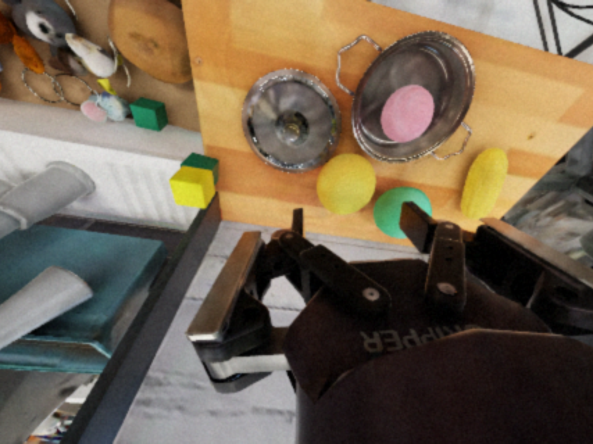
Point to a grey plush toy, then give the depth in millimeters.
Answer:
[52, 29], 238 millimeters

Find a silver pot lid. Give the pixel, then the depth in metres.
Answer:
(279,106), 0.208 metres

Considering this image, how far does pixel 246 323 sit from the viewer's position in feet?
0.226

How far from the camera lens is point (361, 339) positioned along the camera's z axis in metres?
0.062

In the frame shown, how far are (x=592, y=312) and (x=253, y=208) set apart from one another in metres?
0.288

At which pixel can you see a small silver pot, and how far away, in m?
(433, 70), 0.178 m

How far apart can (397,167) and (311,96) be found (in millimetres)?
124

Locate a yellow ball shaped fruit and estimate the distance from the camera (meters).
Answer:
(356, 186), 0.197 meters

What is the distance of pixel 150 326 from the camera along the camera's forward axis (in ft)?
0.587

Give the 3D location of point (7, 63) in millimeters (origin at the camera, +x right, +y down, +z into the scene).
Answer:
(-346, -194, 297)

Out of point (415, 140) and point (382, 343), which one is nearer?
point (382, 343)

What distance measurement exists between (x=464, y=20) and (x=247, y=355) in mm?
898

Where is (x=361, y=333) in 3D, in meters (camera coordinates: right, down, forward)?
(0.020, 0.033, 0.063)

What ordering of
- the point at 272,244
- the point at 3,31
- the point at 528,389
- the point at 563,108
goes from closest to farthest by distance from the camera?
the point at 528,389 → the point at 272,244 → the point at 563,108 → the point at 3,31

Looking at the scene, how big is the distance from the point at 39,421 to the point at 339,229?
51.4cm

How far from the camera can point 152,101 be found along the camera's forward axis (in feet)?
1.031

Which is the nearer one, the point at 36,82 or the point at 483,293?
the point at 483,293

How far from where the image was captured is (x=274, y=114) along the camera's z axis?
0.213 meters

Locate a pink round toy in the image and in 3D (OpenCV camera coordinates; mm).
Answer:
[399, 118], at (83, -82, 163)

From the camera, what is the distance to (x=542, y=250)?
7.8 cm

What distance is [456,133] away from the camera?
0.211 m

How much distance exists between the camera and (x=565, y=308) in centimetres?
6.1
